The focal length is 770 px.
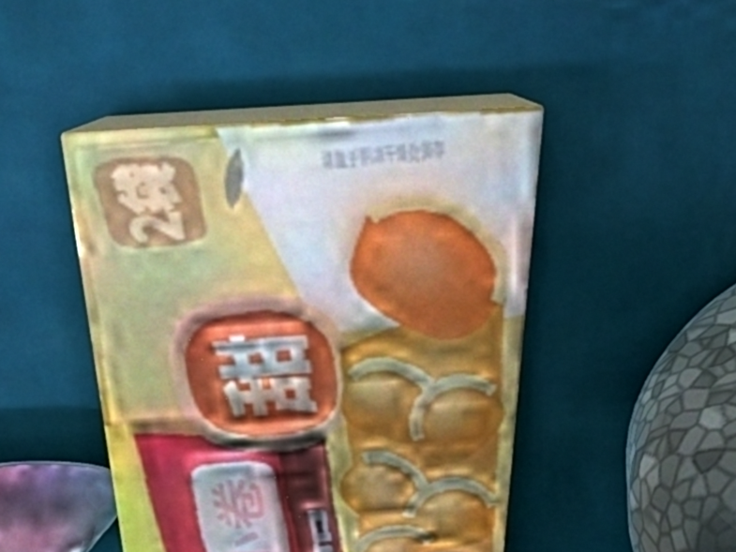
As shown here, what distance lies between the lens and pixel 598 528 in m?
0.17

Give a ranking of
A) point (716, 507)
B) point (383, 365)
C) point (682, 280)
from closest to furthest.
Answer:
1. point (716, 507)
2. point (383, 365)
3. point (682, 280)

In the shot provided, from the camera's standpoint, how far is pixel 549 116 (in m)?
0.14

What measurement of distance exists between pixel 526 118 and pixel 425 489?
2.64 inches

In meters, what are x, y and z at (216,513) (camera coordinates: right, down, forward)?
(-0.028, 0.044, 0.138)

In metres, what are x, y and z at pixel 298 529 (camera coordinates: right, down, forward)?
(-0.013, 0.047, 0.140)

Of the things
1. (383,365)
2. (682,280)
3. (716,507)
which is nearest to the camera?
(716,507)

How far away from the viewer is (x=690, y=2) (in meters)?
0.14

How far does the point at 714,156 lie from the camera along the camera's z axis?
0.482 ft

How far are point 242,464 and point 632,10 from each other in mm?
106

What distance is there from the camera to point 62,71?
0.452 feet

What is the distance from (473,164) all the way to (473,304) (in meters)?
0.02

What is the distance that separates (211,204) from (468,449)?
62mm

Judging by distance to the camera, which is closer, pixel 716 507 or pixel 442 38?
pixel 716 507

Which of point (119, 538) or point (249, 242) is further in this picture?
point (119, 538)

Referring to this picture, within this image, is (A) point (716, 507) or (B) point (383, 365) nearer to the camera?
(A) point (716, 507)

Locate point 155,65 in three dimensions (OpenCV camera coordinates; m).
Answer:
(-0.038, -0.038, 0.138)

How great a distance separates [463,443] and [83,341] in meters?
0.08

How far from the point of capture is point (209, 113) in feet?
0.44

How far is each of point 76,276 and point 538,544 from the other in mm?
116

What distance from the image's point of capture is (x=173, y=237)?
123mm

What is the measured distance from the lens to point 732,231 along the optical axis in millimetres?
151

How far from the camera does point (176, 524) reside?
0.456 feet
